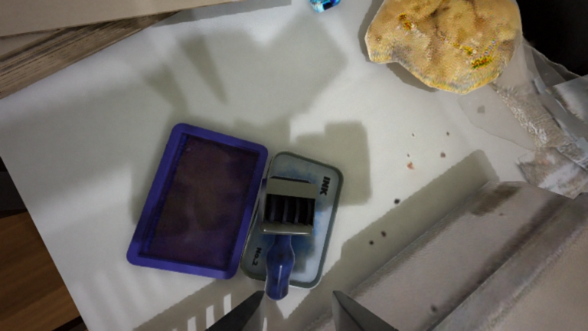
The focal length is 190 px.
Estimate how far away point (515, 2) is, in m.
0.178
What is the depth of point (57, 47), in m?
0.136
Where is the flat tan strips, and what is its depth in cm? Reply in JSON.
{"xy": [53, 39], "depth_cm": 13.1}
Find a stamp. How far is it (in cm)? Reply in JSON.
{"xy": [297, 211], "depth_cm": 13.9}
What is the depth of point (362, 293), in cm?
15.4
